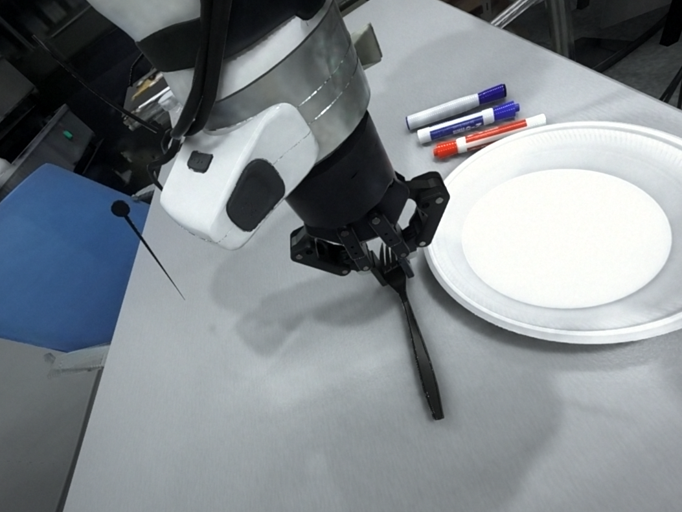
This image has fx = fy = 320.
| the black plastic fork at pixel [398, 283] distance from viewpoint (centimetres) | 31.3 |
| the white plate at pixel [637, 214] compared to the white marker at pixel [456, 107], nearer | white plate |
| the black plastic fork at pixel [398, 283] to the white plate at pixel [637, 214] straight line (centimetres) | 20.5 |
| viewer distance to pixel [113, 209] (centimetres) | 18.3 |
